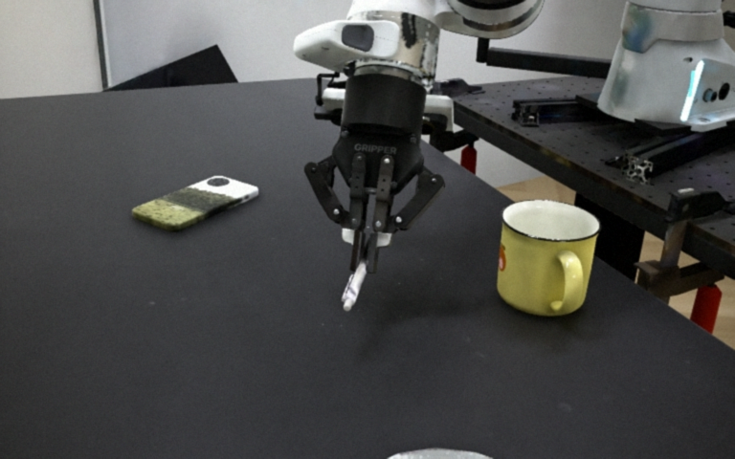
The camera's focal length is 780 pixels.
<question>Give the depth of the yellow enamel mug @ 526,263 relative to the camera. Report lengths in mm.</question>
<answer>724 mm</answer>
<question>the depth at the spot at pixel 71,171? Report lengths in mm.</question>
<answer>1052 mm</answer>
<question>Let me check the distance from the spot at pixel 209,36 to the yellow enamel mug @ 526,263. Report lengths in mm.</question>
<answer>1678 mm</answer>
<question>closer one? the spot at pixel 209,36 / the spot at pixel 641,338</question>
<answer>the spot at pixel 641,338</answer>
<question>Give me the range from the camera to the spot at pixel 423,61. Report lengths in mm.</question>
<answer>694 mm</answer>
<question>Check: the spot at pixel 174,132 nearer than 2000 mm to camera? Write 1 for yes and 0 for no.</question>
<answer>1</answer>
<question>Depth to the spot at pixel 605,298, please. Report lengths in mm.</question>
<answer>783 mm</answer>
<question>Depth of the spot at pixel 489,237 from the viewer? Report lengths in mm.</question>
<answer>905 mm</answer>
